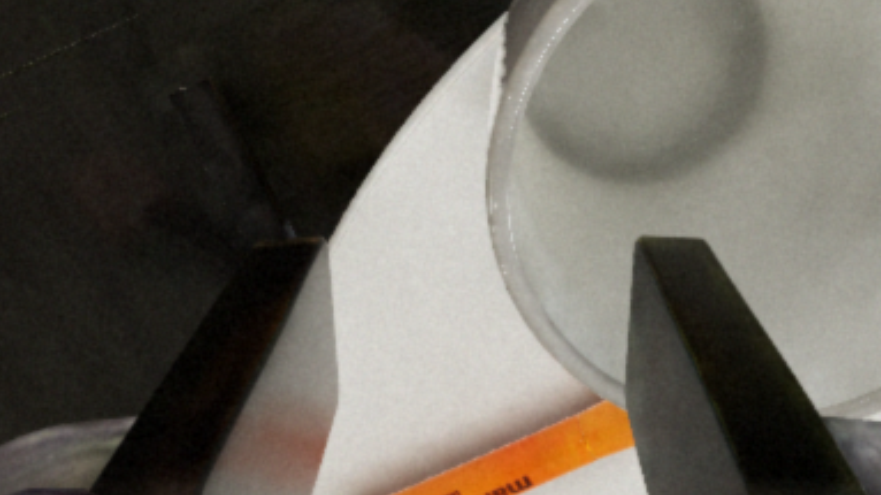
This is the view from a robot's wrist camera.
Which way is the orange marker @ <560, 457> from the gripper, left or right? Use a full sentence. Relative to the gripper, the orange marker @ <560, 457> is on the right.
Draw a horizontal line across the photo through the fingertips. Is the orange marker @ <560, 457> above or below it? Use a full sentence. In the photo, the orange marker @ <560, 457> is below the fingertips.
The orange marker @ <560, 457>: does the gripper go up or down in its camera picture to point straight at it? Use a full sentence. Pointing the TCP at the orange marker @ <560, 457> means moving it in the image down.
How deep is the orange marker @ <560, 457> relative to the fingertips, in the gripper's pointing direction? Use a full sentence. Moving straight along its axis, the tool tip reaches the level of the orange marker @ <560, 457> after 13.4cm.
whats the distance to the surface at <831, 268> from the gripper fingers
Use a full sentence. The gap from the gripper tips to the surface at <831, 268> is around 10.3cm.
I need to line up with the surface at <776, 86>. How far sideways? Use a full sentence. Lining my fingers up with the surface at <776, 86> takes a sideways move of 8.3cm to the right.
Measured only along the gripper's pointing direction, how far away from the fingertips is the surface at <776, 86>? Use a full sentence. The along-axis distance from the fingertips to the surface at <776, 86> works out to 13.1cm.
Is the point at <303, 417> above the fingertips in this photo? No.
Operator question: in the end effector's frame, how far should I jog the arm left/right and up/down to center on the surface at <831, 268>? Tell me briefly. The gripper should go 7.3cm to the right and 3.0cm down.
